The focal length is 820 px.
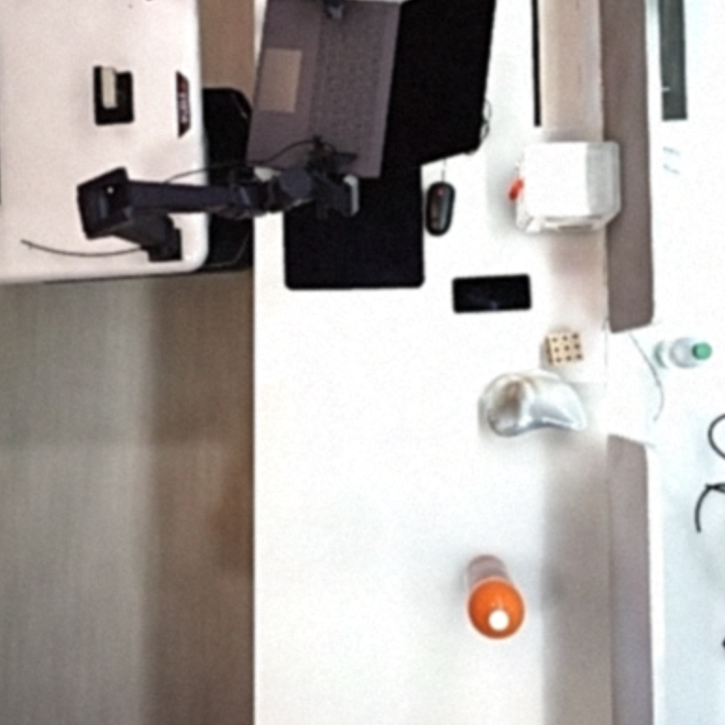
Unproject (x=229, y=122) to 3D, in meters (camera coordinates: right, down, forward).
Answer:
(-0.378, -0.683, 2.315)

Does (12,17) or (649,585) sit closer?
(649,585)

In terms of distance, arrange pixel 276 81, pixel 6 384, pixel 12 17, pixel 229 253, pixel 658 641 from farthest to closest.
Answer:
pixel 6 384 > pixel 229 253 > pixel 12 17 > pixel 276 81 > pixel 658 641

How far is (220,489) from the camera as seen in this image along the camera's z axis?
244.0 cm

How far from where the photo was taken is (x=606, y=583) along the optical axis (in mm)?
1616

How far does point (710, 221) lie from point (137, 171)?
1.16 m

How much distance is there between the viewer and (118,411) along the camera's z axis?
2469mm

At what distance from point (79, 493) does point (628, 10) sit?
196.5 cm

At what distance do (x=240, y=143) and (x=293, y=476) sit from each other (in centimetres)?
108.6

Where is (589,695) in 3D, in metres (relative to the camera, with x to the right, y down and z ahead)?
(0.438, 0.642, 1.616)

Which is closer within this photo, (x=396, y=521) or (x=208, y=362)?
(x=396, y=521)

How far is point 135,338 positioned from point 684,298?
61.73 inches

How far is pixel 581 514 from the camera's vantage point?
1622 mm

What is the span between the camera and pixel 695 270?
1610mm

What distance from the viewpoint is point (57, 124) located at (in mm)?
1722

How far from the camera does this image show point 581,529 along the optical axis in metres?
1.62

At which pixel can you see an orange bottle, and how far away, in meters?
(501, 609), 1.347 meters

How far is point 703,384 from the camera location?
160.6 cm
